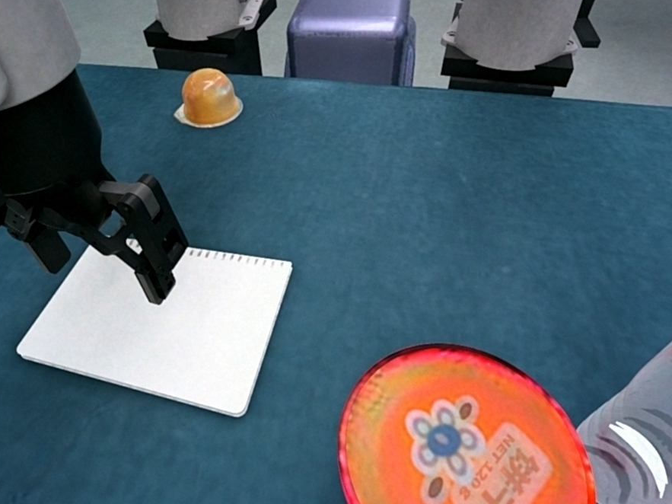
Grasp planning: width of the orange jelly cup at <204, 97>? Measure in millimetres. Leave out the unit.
83
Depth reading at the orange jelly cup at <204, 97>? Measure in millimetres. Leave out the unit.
592
